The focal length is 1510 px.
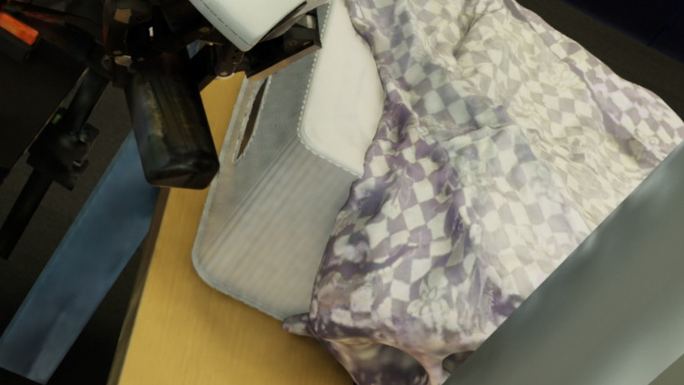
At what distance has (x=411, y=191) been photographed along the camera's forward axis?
42.30 inches

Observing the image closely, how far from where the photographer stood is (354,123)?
1109 mm

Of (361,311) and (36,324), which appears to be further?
(36,324)

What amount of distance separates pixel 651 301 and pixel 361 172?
64.1 centimetres

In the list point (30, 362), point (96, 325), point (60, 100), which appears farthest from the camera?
point (96, 325)

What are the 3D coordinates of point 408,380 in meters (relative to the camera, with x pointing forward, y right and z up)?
(1.133, 0.050, -0.141)

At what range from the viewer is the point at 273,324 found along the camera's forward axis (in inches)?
45.75

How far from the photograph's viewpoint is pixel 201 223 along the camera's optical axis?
118.6cm

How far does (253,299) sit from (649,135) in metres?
0.365

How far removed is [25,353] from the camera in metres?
1.897

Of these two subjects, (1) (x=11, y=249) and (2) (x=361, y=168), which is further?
(1) (x=11, y=249)

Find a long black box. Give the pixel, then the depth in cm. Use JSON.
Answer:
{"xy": [166, 125], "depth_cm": 92.6}

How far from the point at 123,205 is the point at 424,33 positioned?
0.624m

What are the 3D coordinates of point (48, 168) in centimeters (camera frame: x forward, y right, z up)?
(112.4, -21.8, 1.8)

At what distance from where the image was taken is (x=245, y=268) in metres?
1.142

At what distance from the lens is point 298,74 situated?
3.769 ft

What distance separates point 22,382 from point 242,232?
893mm

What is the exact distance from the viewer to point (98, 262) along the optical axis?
1772 millimetres
